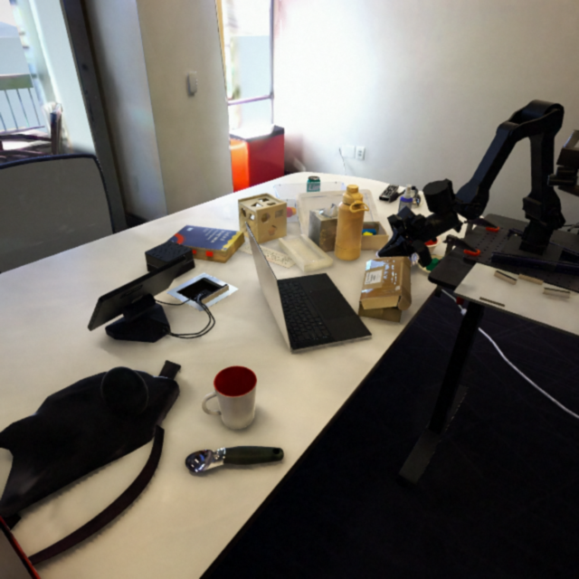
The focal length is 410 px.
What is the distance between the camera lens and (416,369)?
2.08 metres

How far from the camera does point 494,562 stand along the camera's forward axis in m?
1.33

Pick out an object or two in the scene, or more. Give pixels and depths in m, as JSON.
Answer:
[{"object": "shoulder bag", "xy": [70, 448], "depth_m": 0.765}, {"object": "white board", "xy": [527, 305], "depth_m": 0.981}, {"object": "brown cardboard box", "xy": [392, 284], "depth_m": 1.196}, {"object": "blue book", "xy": [212, 245], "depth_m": 1.459}, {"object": "yellow-orange bottle", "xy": [352, 235], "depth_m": 1.419}, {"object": "laptop", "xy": [295, 309], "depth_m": 1.194}]

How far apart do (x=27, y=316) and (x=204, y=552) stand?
87.3 cm

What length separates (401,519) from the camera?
1445 mm

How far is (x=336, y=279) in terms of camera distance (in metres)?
1.37

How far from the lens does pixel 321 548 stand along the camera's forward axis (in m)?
1.36

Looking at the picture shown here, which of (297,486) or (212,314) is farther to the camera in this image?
(297,486)

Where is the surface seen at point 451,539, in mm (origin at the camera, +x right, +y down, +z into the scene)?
(553, 852, 1391)

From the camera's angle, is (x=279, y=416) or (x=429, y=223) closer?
(x=279, y=416)

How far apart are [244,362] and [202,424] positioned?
0.673 ft

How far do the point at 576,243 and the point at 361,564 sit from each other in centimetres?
124.2

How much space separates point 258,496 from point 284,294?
2.097 ft

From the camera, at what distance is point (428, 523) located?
4.710 feet

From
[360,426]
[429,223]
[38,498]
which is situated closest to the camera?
[38,498]

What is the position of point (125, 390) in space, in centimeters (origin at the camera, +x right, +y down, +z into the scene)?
(-32.7, 20.1, 81.3)

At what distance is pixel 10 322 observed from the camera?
114.5cm

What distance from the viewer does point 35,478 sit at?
72.1 centimetres
